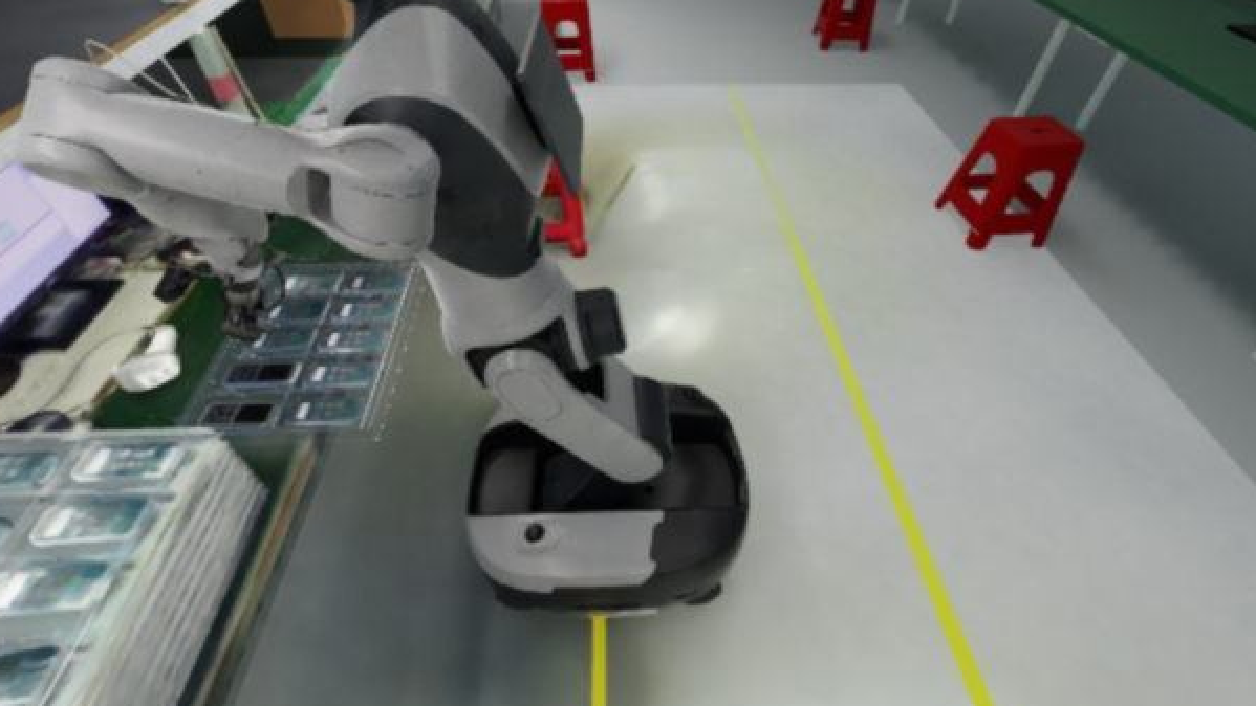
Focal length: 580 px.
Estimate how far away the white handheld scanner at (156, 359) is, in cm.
103.4
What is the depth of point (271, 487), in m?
0.925
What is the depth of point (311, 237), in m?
1.389
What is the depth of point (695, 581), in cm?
135.7
